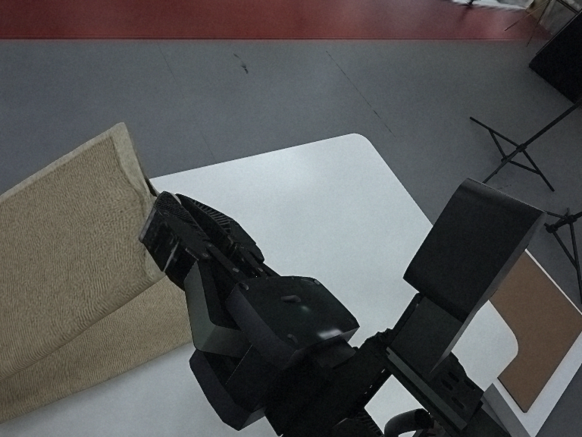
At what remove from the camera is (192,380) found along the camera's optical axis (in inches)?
17.48

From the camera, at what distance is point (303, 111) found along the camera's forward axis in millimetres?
2086

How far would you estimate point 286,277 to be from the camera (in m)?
0.197

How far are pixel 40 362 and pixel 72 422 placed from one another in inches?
3.16

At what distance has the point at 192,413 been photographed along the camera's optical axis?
0.426 m

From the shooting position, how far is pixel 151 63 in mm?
1854

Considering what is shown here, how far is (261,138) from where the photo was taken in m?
1.840

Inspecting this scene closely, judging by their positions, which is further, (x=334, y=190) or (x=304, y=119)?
(x=304, y=119)

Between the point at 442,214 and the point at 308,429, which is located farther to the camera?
the point at 308,429

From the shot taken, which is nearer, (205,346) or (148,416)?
(205,346)

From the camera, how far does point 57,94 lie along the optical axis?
1.545 meters

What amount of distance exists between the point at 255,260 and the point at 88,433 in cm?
33.9

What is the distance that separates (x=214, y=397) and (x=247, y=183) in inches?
20.08

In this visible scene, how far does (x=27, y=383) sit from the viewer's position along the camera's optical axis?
0.374 m

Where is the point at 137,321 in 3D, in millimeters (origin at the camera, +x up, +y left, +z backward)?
(-141, 211, -451)

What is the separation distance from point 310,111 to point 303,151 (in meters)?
1.466

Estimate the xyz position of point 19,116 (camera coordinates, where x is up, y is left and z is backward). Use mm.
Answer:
(442, 1177, -1423)
